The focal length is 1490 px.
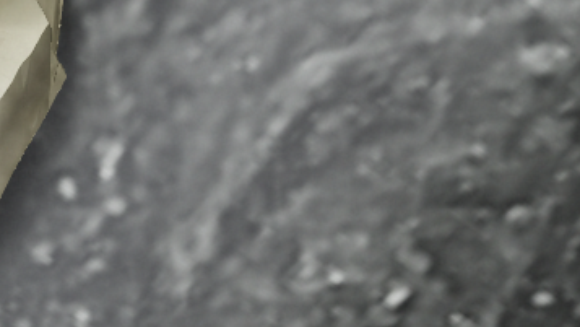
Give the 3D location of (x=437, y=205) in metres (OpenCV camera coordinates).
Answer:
(0.021, 0.006, 0.212)

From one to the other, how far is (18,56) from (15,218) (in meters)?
0.049

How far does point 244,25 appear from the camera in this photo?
19.7 cm

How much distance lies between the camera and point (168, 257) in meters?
0.214

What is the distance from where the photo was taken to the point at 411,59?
0.200 meters

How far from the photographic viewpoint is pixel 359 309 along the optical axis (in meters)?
0.220

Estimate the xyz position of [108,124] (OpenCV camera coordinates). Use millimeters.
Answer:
(-25, -5, 203)

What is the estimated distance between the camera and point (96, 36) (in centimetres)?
19.6

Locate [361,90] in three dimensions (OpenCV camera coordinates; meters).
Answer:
(0.010, -0.010, 0.202)

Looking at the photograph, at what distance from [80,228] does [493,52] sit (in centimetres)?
6.3

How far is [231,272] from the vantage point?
216mm

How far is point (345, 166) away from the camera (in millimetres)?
208

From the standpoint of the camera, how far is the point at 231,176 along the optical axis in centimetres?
20.8

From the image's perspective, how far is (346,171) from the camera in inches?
8.20
